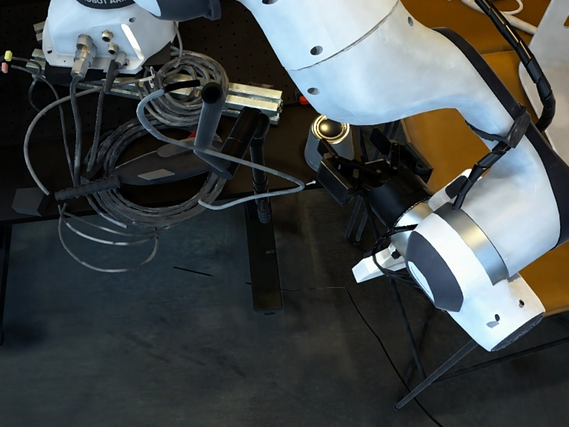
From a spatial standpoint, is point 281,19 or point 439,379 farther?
point 439,379

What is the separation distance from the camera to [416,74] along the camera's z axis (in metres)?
0.503

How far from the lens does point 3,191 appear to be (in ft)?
3.173

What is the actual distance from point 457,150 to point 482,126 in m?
0.432

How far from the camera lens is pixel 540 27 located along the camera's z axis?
93.6cm

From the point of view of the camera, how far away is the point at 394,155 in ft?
2.709

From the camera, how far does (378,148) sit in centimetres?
87.5

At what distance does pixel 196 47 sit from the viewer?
1.065 meters

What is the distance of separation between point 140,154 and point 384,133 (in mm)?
480

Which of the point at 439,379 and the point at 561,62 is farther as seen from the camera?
the point at 439,379

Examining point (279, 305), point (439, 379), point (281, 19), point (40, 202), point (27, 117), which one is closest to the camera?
point (281, 19)

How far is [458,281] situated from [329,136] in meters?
0.371

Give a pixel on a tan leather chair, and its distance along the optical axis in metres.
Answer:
(568,276), 0.876 metres

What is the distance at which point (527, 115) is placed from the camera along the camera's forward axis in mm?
560

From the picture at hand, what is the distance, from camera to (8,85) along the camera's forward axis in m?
1.046

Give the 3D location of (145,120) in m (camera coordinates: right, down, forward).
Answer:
(-0.102, -0.068, 0.451)

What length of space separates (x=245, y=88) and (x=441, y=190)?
38.4cm

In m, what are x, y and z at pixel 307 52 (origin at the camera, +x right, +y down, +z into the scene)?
(0.018, -0.125, 0.483)
